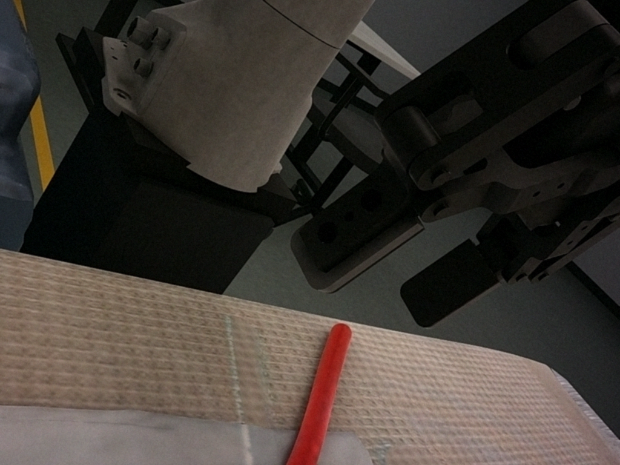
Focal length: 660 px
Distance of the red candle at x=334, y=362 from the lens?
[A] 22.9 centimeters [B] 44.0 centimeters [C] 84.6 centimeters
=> [B] 44.0 centimeters
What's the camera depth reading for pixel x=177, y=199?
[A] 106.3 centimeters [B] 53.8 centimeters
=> [B] 53.8 centimeters
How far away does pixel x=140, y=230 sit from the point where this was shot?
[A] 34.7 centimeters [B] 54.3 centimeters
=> [B] 54.3 centimeters
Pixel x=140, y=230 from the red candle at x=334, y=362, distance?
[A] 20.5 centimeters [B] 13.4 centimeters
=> [A] 20.5 centimeters
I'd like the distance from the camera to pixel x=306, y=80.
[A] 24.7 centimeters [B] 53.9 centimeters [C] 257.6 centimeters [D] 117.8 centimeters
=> [B] 53.9 centimeters
